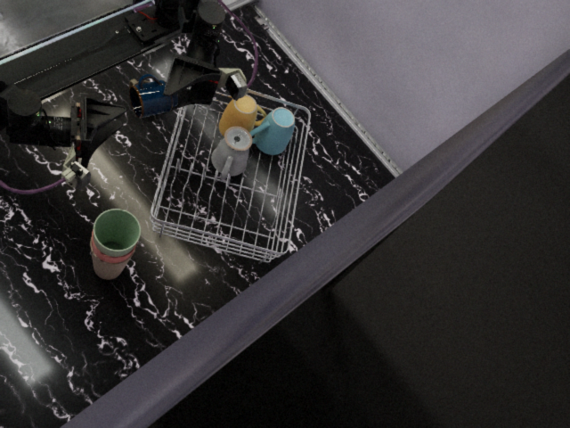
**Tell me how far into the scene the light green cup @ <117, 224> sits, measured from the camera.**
1.34m

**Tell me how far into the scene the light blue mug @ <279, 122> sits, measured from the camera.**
1.59m

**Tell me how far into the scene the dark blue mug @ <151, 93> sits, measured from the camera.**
1.31m

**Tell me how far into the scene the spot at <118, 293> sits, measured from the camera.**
1.43m

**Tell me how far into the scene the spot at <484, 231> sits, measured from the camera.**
2.78m

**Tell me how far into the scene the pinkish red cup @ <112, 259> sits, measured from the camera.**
1.30m

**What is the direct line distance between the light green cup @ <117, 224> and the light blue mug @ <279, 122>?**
0.47m

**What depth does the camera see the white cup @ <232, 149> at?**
1.53m

